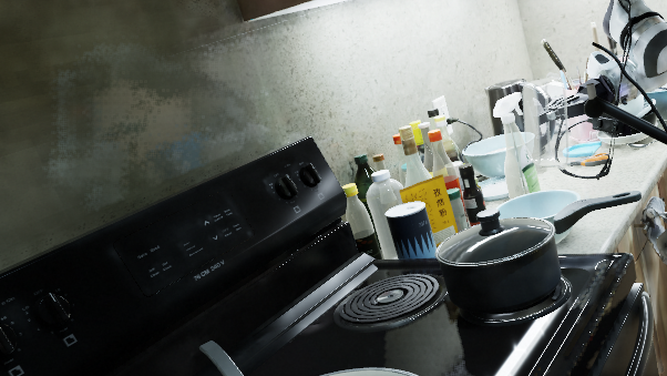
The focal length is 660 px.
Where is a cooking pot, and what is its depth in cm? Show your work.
Pixel: (509, 281)
Endpoints: (447, 293), (560, 267)
Span in pixels = √((560 − 447)² + (293 − 267)²) = 116 px
Real span ≈ 18.0 cm
Depth = focal length × real span ÷ span in pixels = 660 × 18.0 ÷ 116 = 102.4 cm
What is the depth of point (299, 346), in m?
1.105
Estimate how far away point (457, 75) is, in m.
2.060
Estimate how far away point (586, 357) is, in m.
0.881
